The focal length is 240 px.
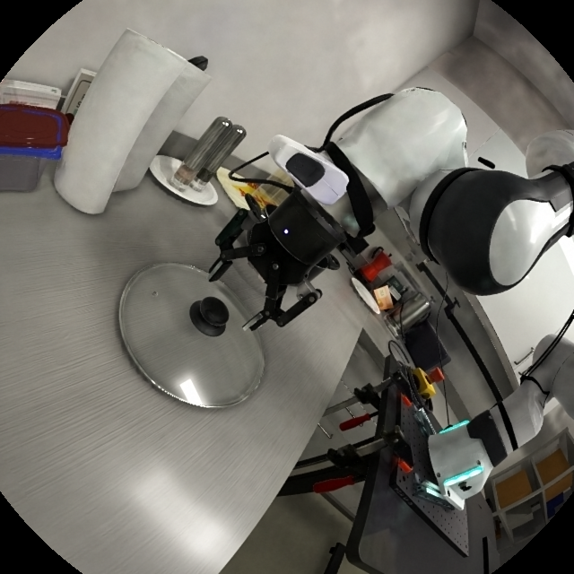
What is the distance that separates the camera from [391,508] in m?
0.22

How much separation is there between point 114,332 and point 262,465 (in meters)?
0.25

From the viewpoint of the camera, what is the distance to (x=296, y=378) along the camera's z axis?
43.2 centimetres

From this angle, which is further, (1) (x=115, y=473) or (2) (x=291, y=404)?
(2) (x=291, y=404)

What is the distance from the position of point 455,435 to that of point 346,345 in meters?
0.41

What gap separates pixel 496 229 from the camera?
109mm

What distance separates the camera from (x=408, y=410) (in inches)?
18.07

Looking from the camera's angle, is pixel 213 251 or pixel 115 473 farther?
pixel 213 251

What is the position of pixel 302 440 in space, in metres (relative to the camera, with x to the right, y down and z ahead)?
(0.025, 0.247, 0.336)

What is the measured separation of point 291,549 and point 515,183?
1.68 meters

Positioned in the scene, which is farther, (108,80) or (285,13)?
(285,13)

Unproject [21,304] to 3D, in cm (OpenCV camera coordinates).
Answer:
(-29.1, 1.9, 14.9)

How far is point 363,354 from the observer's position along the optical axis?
0.95 metres

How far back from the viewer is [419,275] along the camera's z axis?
136.7cm

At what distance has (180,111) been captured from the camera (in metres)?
0.33

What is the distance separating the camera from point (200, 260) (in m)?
0.45

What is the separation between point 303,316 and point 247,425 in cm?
35.5
